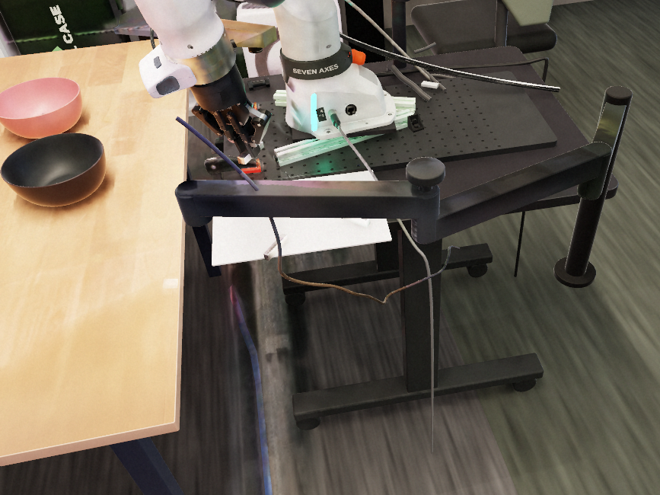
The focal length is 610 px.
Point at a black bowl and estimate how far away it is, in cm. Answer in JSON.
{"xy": [54, 158], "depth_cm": 113.9}
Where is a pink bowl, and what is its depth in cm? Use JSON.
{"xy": [14, 110], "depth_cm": 127.1}
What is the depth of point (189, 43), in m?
0.78
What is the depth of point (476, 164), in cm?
117.7
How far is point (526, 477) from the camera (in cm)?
148.3
